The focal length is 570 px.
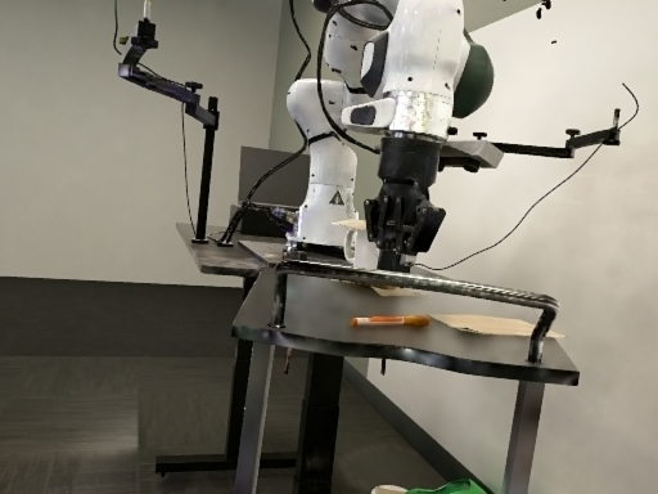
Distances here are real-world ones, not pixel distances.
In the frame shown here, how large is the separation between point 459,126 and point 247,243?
1.369m

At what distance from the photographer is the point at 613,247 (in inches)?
66.44

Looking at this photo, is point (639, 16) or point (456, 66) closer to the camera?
point (456, 66)

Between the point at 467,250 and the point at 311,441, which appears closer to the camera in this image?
the point at 311,441

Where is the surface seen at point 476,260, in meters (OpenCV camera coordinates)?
(0.603, 0.055, 2.355)

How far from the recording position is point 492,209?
2270 millimetres

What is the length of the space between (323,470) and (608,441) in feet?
2.879

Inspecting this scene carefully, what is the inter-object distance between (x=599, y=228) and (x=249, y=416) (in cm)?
141.8

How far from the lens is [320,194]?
134.8 centimetres

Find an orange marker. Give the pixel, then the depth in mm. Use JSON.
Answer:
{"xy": [391, 322], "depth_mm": 723}

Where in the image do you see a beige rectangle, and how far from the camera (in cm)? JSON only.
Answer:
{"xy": [514, 327], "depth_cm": 81.2}

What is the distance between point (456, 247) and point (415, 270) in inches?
42.77

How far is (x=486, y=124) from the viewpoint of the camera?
7.723 ft

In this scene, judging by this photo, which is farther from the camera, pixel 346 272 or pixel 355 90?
pixel 355 90

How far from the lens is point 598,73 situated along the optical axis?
70.60 inches

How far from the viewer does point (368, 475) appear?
7.938 feet

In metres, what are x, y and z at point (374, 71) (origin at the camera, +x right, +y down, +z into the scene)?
(0.058, -0.223, 0.731)

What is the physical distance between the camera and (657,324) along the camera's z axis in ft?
5.022

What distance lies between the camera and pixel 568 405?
1813mm
